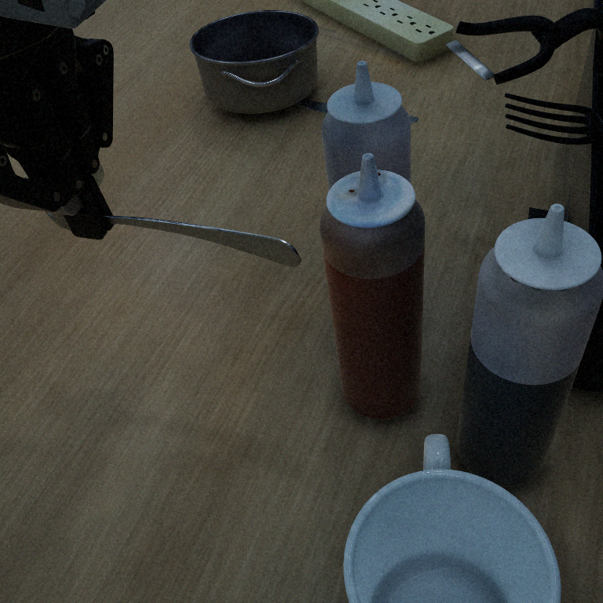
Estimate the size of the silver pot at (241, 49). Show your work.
Real span ≈ 11.2 cm
Edges: (197, 67), (317, 56)
Span in the image = √((317 - 197)² + (67 - 56)²) = 121 px
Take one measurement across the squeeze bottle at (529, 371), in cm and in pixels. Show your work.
Real span ≈ 4.6 cm
Edges: (467, 360), (573, 380)
Span in the image = √((573 - 467)² + (380 - 360)²) = 108 px
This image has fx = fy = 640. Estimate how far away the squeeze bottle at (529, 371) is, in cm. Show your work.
Depth = focal length × real span / span in the image = 640 × 4.6 / 108 = 27.3 cm
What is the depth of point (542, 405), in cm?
28.0
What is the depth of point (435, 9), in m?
0.716
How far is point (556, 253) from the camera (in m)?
0.239
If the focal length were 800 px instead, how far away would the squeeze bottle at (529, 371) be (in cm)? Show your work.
Depth = focal length × real span / span in the image = 800 × 4.6 / 108 = 34.1 cm
